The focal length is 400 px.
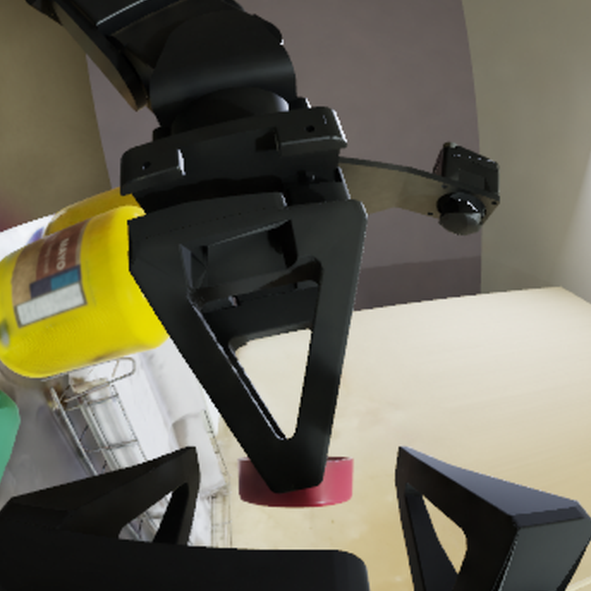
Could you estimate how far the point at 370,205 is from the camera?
0.17 metres

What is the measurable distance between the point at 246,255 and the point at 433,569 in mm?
105

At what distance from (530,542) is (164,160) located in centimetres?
12.1

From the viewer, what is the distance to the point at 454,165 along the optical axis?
147mm

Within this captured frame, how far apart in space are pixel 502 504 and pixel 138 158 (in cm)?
12.1

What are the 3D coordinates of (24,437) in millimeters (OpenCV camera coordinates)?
(-310, 139, 355)

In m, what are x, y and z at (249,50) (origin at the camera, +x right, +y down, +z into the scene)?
(-0.018, -0.100, 0.140)

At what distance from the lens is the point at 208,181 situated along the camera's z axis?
121mm

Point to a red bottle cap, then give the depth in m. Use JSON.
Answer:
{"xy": [344, 476], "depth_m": 0.108}

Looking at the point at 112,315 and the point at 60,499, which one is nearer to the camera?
the point at 60,499

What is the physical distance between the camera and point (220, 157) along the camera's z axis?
0.11 m

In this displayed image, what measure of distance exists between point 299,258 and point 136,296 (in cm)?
26.5

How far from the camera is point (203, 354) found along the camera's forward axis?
0.10 m

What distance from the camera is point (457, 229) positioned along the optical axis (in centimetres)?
15.2

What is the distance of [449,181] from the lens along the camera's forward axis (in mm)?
144

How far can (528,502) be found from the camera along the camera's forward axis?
5.7 cm

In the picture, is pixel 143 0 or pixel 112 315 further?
pixel 112 315

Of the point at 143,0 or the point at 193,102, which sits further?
the point at 143,0
